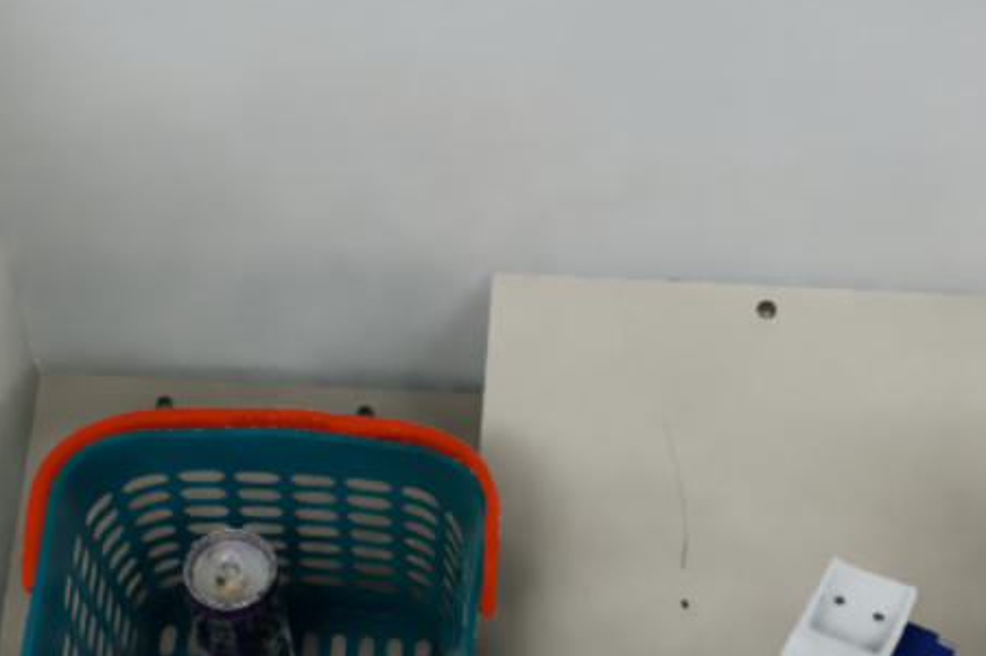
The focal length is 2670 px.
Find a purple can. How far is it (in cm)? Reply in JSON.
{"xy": [254, 604], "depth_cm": 156.0}
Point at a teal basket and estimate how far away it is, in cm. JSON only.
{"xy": [263, 442], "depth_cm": 157.7}
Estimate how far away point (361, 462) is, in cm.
158.2
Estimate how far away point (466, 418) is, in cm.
178.8
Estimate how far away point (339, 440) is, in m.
1.565
